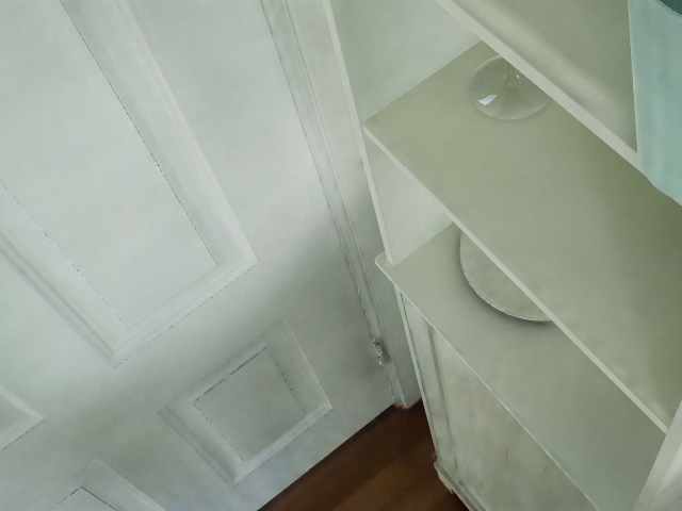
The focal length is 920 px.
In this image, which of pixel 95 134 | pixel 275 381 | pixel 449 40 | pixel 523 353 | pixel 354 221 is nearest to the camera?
pixel 449 40

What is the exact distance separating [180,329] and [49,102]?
0.430m

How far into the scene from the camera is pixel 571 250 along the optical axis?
68.8 cm

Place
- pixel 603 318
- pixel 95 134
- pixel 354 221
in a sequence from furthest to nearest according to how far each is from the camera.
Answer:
pixel 354 221, pixel 95 134, pixel 603 318

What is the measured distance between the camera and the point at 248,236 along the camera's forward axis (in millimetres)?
1123

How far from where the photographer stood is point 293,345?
1399 mm

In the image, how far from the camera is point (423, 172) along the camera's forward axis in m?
0.744

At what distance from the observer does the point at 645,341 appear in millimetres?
644

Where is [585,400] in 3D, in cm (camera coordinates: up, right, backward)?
(-14.0, 23.6, -88.8)

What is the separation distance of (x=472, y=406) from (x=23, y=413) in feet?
1.772

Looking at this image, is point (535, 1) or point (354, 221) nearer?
point (535, 1)

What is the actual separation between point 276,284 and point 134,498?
45.1cm

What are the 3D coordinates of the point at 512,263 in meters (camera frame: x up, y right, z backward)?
(-0.006, 0.128, -0.691)

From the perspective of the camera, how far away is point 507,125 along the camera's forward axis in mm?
754

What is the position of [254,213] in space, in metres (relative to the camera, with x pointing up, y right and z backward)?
(0.050, -0.103, -1.097)

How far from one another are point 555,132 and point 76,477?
2.814 ft

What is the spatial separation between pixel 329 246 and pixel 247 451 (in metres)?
0.469

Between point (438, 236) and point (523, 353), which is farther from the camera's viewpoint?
point (438, 236)

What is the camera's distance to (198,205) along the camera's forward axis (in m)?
1.038

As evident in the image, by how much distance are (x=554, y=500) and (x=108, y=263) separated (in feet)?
1.872

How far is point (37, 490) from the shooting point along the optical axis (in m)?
1.215

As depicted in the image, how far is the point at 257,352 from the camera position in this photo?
1341mm
